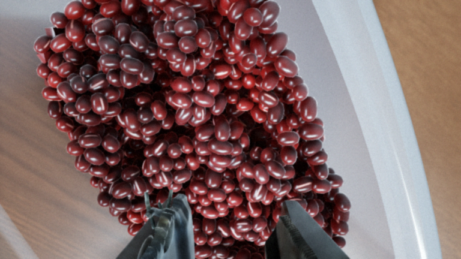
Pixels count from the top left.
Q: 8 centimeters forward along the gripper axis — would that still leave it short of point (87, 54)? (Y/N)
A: N
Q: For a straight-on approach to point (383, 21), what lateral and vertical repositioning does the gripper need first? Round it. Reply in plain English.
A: Shift it 6 centimeters to the right and 3 centimeters up.
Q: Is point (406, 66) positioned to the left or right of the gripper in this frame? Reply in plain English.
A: The answer is right.
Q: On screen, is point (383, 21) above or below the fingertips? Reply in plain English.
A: In the picture, point (383, 21) is above the fingertips.
